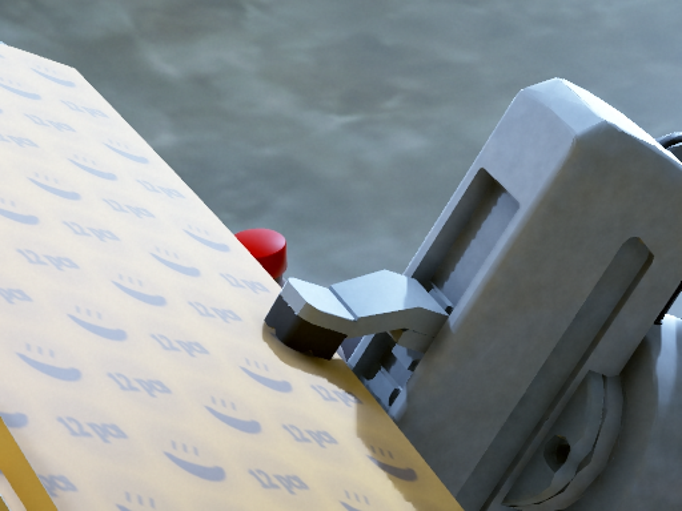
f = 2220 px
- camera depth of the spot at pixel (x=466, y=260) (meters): 0.7
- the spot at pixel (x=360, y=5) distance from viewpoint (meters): 2.3
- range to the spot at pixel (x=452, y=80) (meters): 2.1
